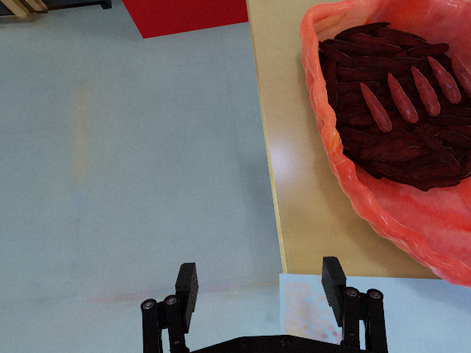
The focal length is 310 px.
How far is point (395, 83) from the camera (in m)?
0.270
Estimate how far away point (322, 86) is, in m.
0.256
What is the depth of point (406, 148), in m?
0.263
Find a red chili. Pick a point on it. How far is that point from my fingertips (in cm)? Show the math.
Where the fingertips would meet: at (259, 274), depth ~ 17.3 cm
Red chili: at (379, 118), depth ~ 26.3 cm
Forward = object depth - fingertip depth = 26.3 - 17.3 = 9.0 cm
Right of the fingertips ~ 10.5 cm
Down from the fingertips ~ -10.4 cm
Distance = sqrt(forward**2 + right**2 + down**2) = sqrt(9.0**2 + 10.5**2 + (-10.4)**2) = 17.3 cm
